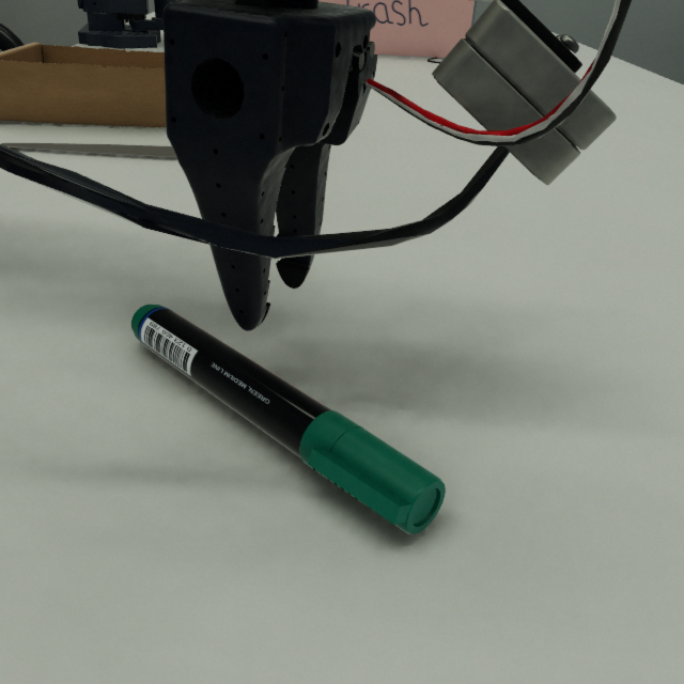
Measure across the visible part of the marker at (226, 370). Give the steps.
True size ≈ 1.6 cm
Edges: (212, 394), (239, 351)
Size in pixels = sqrt((239 - 212)^2 + (394 - 351)^2) = 51 px
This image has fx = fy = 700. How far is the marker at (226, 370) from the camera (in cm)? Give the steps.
Distance = focal length * true size / size in pixels = 700 * 1.6 / 51 = 22.0 cm
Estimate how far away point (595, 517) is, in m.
0.196
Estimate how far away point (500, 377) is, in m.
0.258
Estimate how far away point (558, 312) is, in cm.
30.8
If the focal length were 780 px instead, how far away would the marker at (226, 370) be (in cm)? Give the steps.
Distance = focal length * true size / size in pixels = 780 * 1.6 / 51 = 24.5 cm
